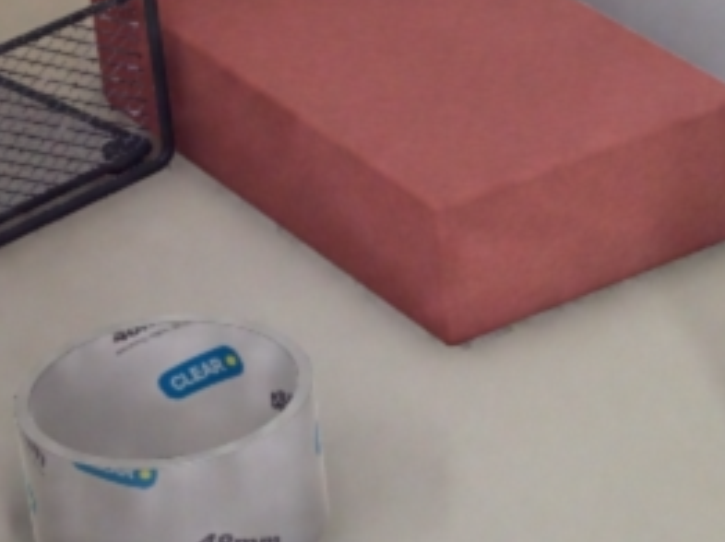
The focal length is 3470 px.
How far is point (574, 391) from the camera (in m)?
1.08
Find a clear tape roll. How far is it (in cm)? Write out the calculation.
Pixel: (114, 432)
Endpoints: (25, 476), (320, 444)
Size in pixels = sqrt((320 - 25)^2 + (476 - 444)^2) = 297 px
Actual size ≈ 8.4 cm
Distance from the camera = focal length * actual size / size in pixels = 3470 * 8.4 / 297 = 98.1 cm
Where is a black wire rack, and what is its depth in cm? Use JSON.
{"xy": [56, 114], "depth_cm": 117.9}
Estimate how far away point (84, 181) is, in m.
1.20
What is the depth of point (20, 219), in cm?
119.2
